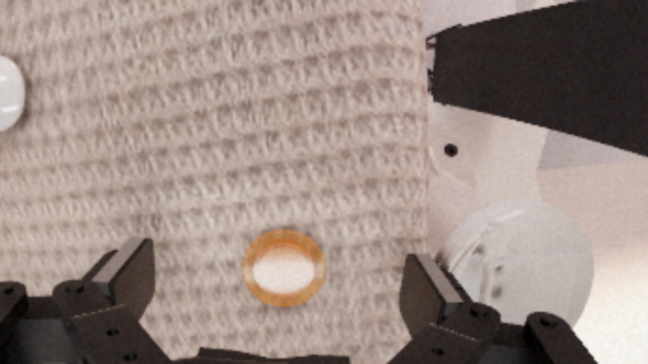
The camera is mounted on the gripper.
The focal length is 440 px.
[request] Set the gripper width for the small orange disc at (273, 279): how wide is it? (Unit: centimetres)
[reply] Best guess: 2.9 centimetres.
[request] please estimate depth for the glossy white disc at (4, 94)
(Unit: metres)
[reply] About 0.140 metres from the camera.
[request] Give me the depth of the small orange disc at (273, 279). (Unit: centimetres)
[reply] About 15.6 centimetres from the camera.
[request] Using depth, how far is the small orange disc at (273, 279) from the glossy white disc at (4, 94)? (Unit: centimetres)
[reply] I'd say 12.1 centimetres.
